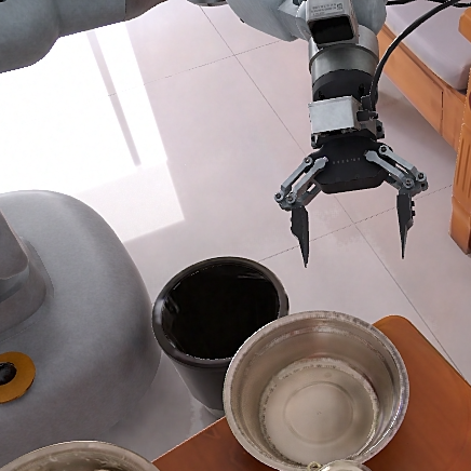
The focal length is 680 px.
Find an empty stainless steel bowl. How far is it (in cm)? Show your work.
Pixel: (326, 413)
Endpoints: (224, 411), (406, 371)
Apparent size = sqrt((406 - 224)**2 + (411 - 371)**2) = 186 px
Physical size ~ 21.8 cm
Distance = focal length * physical size / apparent size = 680 * 21.8 / 186 = 79.7 cm
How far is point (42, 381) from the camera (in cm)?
112.6
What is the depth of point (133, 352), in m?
1.225
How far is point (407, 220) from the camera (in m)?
0.648
